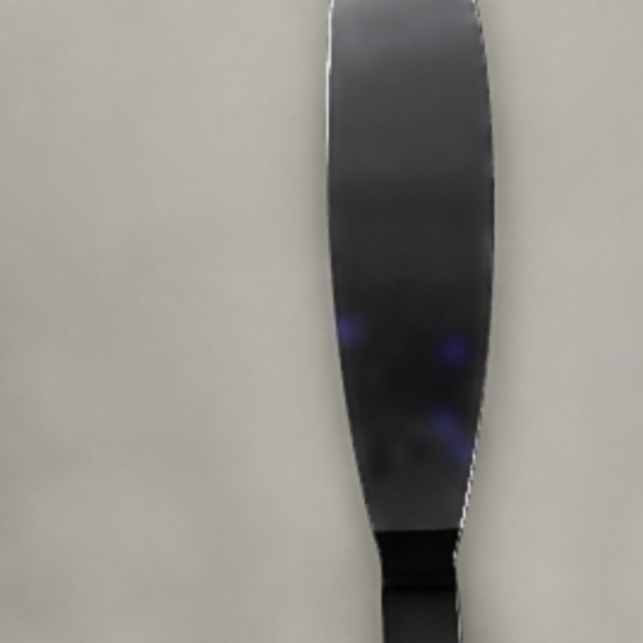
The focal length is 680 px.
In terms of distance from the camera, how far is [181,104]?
0.249 ft

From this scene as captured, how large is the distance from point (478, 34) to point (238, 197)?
0.105ft

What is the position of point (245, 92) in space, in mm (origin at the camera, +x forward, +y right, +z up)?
(75, -9, 26)

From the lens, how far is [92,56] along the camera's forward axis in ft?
0.256

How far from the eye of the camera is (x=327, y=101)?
71mm

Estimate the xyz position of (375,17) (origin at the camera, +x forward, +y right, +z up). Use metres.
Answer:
(0.070, 0.005, 0.033)

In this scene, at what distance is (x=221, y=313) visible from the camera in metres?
0.076

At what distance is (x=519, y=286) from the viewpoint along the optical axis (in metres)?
0.070

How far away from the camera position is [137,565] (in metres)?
0.078

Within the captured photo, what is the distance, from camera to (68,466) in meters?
0.079

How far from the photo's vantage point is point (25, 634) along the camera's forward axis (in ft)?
0.268

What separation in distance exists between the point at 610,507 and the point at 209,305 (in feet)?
0.164
